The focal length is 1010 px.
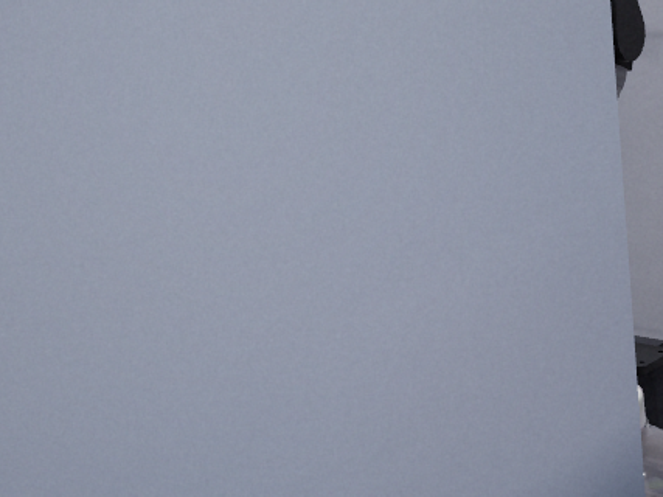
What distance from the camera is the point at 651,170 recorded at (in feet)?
6.58

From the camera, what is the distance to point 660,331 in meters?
2.07

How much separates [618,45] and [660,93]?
0.90 meters

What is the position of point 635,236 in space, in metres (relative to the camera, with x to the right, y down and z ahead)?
(0.624, -0.024, 2.064)

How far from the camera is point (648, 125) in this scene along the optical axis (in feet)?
6.52

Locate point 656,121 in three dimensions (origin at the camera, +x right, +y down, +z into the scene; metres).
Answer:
(0.637, -0.248, 1.974)

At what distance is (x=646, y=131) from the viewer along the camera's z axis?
1.99 metres

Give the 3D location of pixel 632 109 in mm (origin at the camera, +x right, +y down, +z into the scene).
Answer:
(600, -277, 2005)

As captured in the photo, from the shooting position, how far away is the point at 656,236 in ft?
6.66

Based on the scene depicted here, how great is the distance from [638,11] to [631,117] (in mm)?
912

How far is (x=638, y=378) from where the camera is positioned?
3.785 feet

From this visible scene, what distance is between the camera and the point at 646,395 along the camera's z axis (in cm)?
116.9

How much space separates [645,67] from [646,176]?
0.706ft

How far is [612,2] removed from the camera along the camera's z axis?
1101mm

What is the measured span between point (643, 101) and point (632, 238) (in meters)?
0.28

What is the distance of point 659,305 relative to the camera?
2.06 m
